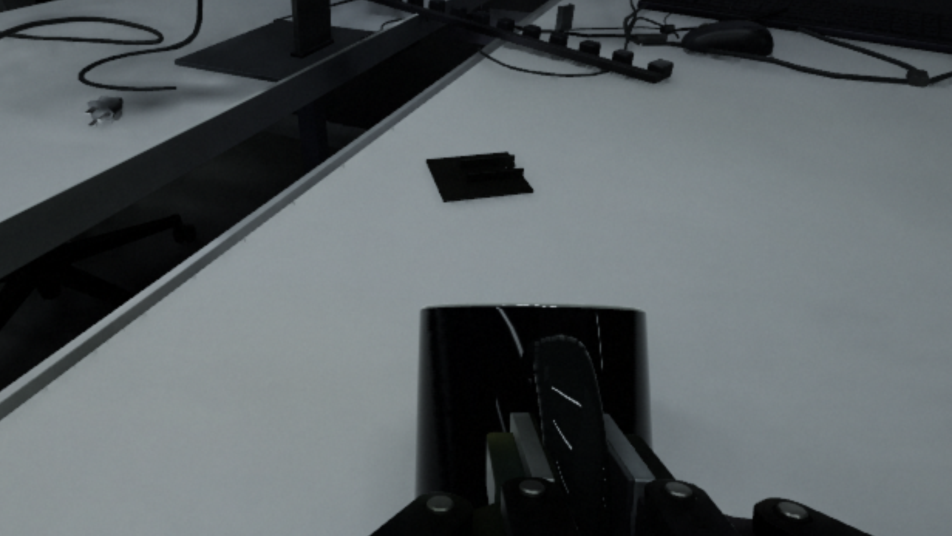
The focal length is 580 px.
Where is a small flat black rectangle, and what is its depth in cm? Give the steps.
Position in the image: (472, 178)
Edges: (434, 180), (523, 171)
Span in the image = √((523 − 434)² + (180 − 171)²) = 89 px
Real span ≈ 7.7 cm
Depth = focal length × real span / span in the image = 580 × 7.7 / 89 = 50.2 cm
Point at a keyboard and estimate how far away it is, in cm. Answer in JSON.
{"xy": [727, 5], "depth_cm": 96.5}
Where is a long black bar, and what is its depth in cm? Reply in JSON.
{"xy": [618, 65], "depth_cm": 72.1}
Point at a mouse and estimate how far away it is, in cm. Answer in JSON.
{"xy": [748, 40], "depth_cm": 77.5}
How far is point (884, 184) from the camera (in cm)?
49.9
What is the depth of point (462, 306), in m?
0.18
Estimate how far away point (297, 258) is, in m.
0.41
